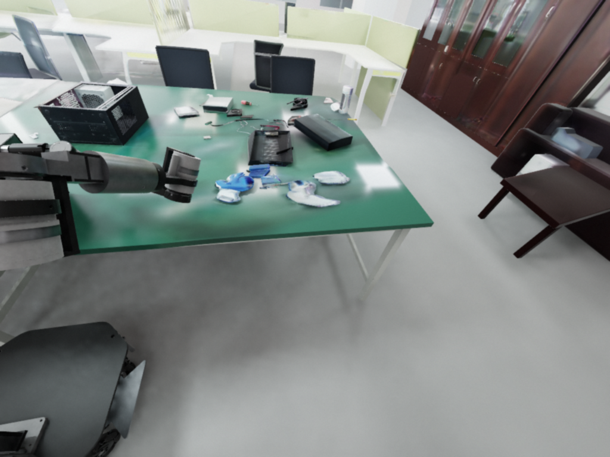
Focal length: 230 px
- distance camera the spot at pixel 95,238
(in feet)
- Depth: 2.5 ft.
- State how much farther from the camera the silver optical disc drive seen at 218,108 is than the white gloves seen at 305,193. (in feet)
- About 1.7 ft.
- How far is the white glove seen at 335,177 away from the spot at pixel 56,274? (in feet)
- Estimated: 5.9 ft.
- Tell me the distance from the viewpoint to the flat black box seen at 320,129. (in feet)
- The camera is 4.6 ft from the flat black box seen at 320,129.
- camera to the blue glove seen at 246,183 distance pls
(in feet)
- I'd say 3.3 ft.
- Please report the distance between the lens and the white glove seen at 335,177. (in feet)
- 3.7 ft or so.
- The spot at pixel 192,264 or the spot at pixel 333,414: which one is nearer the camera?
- The spot at pixel 333,414 is closest.
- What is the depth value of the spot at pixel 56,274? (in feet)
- Looks like 4.7 ft.
